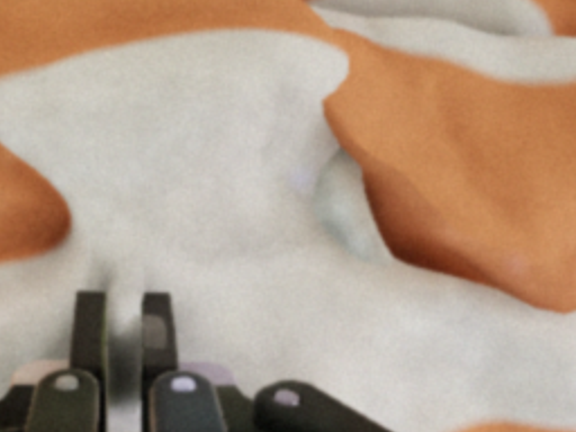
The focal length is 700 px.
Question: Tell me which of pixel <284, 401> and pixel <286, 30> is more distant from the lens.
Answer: pixel <286, 30>

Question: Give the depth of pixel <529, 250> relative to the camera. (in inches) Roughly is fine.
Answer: 8 inches

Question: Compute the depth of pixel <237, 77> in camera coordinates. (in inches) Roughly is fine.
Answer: 7 inches

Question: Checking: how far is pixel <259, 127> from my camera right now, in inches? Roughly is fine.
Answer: 7 inches

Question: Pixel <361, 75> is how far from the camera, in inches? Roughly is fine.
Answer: 8 inches

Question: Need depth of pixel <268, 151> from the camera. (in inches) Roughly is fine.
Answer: 7 inches

